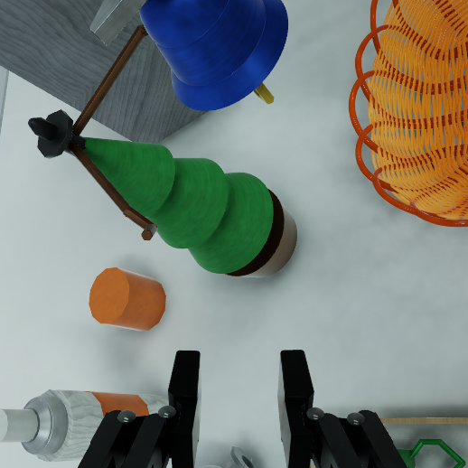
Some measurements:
[request] Tell me the distance between the camera and the tree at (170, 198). Answer in centimetres.
[reply] approx. 27.5 cm
[request] You're trying to reach the hook. Move left or right?
[reply] right
[request] To grab the orange lid, do I steer left or right?
[reply] left
[request] Tool tip moves 40 cm along its heading. Still short of the orange lid afterwards? (yes/no)
[reply] no
[request] How far is the hook from me, looking through this camera? Answer in centimetres.
[reply] approx. 27.9 cm
[request] fingertips to the bell under 4.7 cm? (yes/no)
[reply] no
[request] On which side, left or right, of the fingers is the tree?
[reply] left
